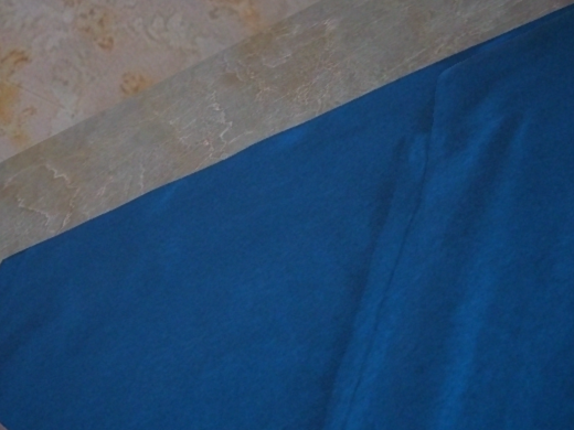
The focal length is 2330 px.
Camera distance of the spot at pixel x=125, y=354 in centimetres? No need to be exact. 84cm
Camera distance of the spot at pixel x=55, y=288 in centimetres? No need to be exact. 94cm
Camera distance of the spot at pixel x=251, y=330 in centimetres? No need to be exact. 80cm
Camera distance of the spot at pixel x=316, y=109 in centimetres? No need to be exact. 97cm
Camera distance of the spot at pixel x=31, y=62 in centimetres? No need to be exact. 118cm
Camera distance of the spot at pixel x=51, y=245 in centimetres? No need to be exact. 99cm
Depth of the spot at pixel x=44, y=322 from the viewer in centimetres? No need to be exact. 91cm
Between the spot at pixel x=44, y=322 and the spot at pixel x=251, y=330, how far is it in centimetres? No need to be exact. 14cm
